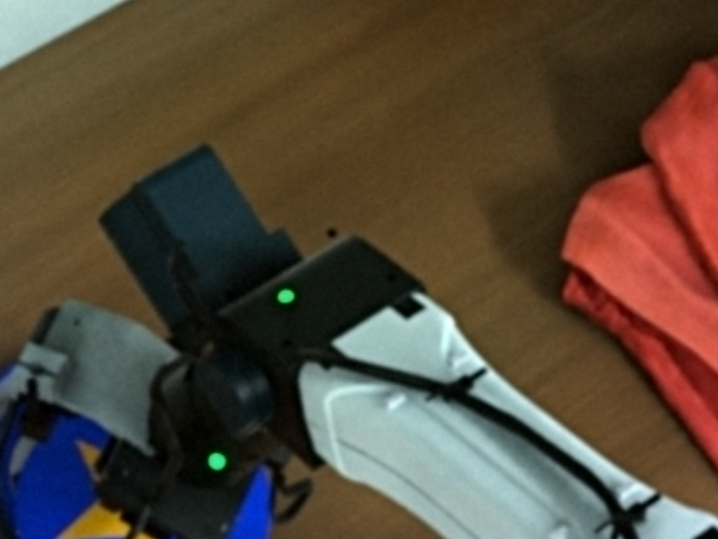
- What is the depth value of the point at 49,182?
- 1.25 m.
- Estimate how far from the lens the point at 286,287 is.
- The camera is 0.87 m from the point at 286,287.
- The point at 705,304 is how far from the camera?
- It's roughly 1.21 m from the lens.
- I'm trying to tell which is farther from the camera, the point at 618,56 or the point at 495,526.
- Farther: the point at 618,56
- How far from the point at 705,304 is the point at 618,56?
- Around 0.20 m, point to point.
- What's the depth of the point at 151,314 in this frame?
- 1.22 m from the camera.
